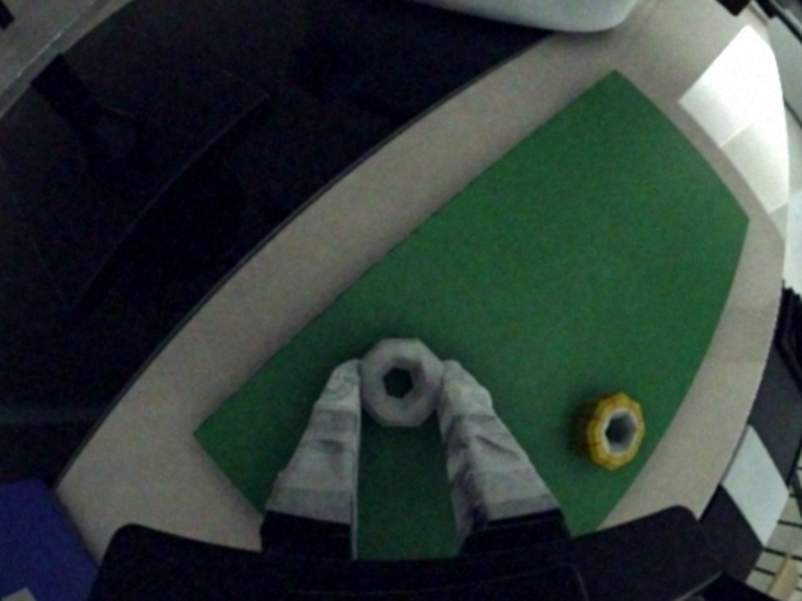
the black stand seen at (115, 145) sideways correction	14.2cm to the left
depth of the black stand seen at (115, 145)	13.3cm
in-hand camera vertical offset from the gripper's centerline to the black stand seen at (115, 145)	8.8cm up
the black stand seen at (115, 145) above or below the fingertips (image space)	above
